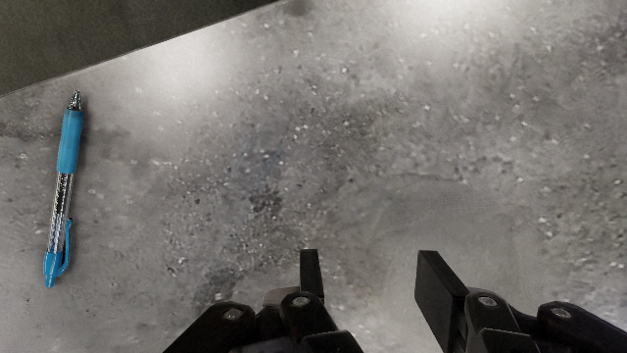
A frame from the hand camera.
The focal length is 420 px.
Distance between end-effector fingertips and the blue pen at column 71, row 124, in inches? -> Around 8.4 inches.
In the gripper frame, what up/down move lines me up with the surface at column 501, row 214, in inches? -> Down 0.6 inches.
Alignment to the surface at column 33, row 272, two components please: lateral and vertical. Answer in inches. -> Left 8.5 inches, down 2.5 inches.
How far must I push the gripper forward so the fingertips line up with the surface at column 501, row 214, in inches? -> Around 4.2 inches.
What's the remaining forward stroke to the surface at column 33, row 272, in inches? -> Around 5.4 inches.
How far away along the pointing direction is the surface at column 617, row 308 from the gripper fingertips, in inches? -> Around 3.8 inches.
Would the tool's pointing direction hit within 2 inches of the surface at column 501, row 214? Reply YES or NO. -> NO.
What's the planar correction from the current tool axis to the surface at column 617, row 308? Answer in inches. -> Right 7.6 inches, down 3.2 inches.
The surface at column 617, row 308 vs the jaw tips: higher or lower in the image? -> Lower.
